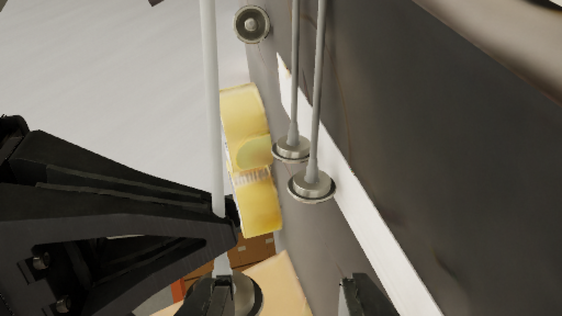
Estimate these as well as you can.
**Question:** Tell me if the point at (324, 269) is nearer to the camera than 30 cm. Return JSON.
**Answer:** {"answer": false}

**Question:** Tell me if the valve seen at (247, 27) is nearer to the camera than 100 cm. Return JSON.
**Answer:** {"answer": true}

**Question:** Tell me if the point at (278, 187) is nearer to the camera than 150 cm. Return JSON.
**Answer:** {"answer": true}

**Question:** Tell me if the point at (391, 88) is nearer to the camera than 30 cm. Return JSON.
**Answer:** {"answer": true}

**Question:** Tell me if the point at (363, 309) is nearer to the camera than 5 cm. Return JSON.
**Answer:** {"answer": false}

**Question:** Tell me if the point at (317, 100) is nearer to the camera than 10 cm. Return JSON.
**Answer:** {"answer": false}

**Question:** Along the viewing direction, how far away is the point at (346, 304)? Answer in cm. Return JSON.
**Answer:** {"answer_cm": 8.3}

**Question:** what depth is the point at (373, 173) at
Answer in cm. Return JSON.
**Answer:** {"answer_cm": 27.9}

